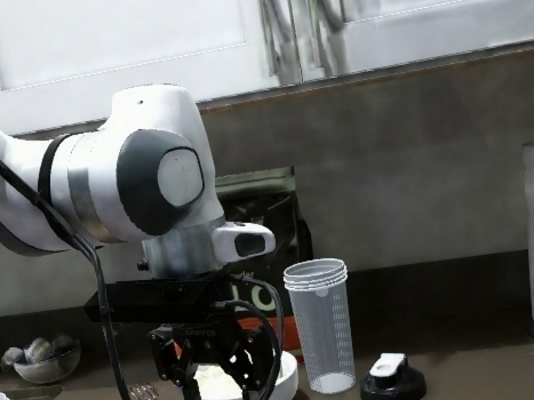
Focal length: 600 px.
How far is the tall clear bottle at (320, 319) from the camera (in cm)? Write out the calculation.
True size: about 20.2 cm
Edges: (313, 260), (330, 394)
Size in the image = sqrt((330 - 313)^2 + (394 - 260)^2) = 135 px
Depth = focal length * true size / size in the image = 600 * 20.2 / 135 = 89.8 cm
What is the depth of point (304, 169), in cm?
110.4
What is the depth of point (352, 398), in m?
0.874
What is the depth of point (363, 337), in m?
1.093
